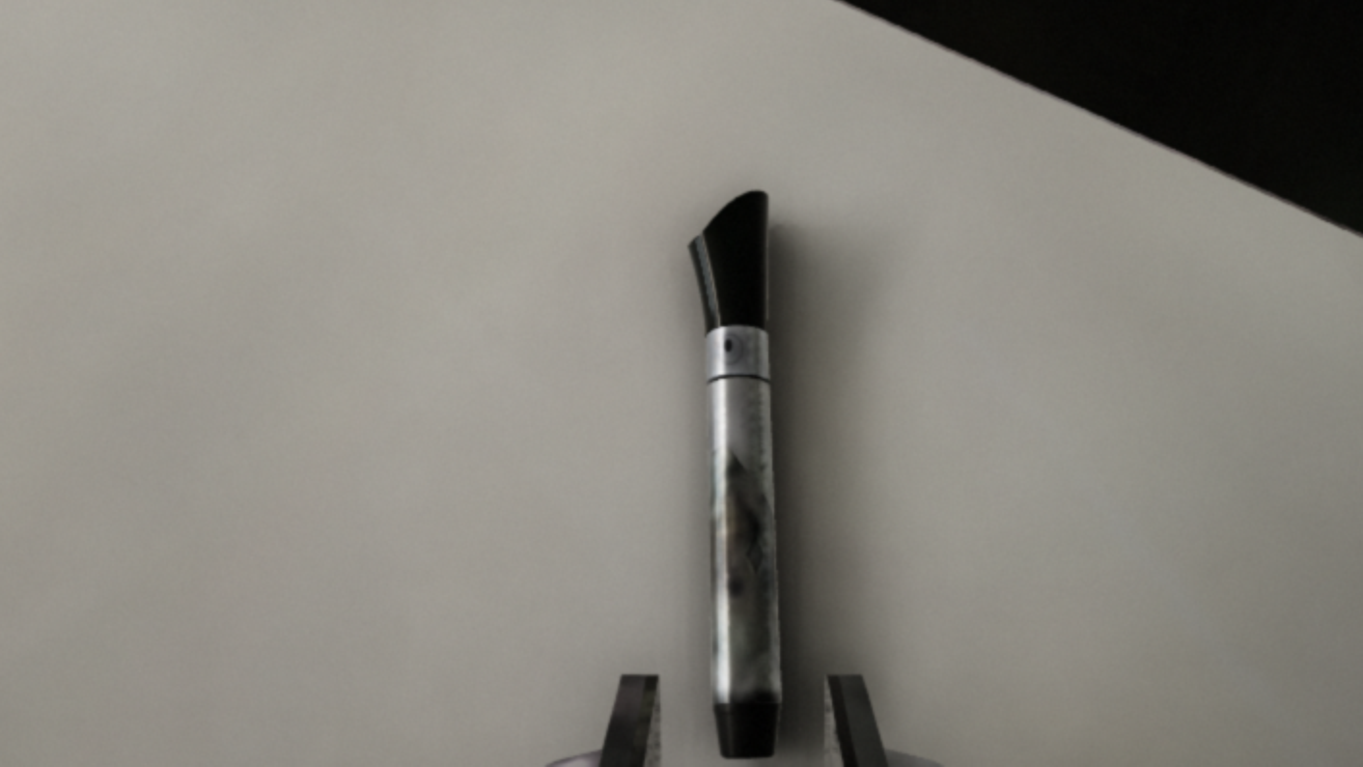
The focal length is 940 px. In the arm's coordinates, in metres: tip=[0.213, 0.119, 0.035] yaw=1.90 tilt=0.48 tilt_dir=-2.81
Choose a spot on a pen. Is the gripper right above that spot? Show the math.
Pen: pixel (740, 624)
Spot straight below the gripper: (742, 721)
Offset right in the picture ≈ 0.000 m
Offset up in the picture ≈ 0.020 m
Picture right, in the arm's axes = (cos(yaw), sin(yaw)) = (cos(1.90), sin(1.90)) = (-0.323, 0.946)
Picture up, in the arm's axes = (-sin(yaw), cos(yaw)) = (-0.946, -0.323)
Move = offset right * picture right + offset up * picture up = 0.000 * (-0.323, 0.946) + 0.020 * (-0.946, -0.323) = (-0.019, -0.006) m
Target = tip + move = (0.213, 0.119) + (-0.019, -0.006) = (0.194, 0.113) m
Length of the move = sqrt((-0.019)^2 + (-0.006)^2) = 0.01992 m
Lined up (within 0.02 m)? 0.01992 < 0.02, so yes
